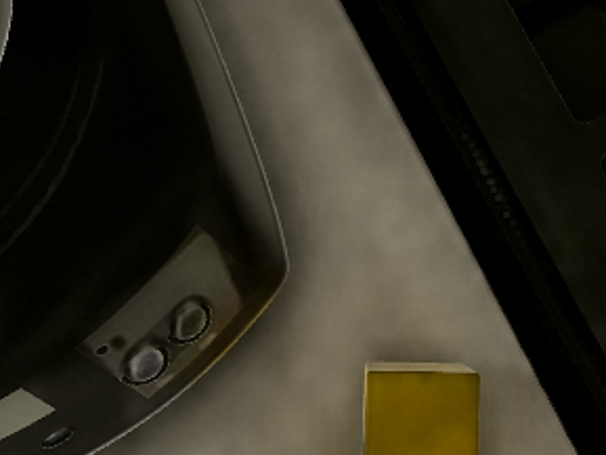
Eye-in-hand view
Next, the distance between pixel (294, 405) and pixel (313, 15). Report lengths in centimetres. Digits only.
11.2
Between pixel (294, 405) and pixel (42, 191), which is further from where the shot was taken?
pixel (294, 405)
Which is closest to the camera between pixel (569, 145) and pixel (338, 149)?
pixel (569, 145)
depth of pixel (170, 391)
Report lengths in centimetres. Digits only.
18.1
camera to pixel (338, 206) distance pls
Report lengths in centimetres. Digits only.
20.1
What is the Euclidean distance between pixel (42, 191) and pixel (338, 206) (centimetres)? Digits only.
7.7
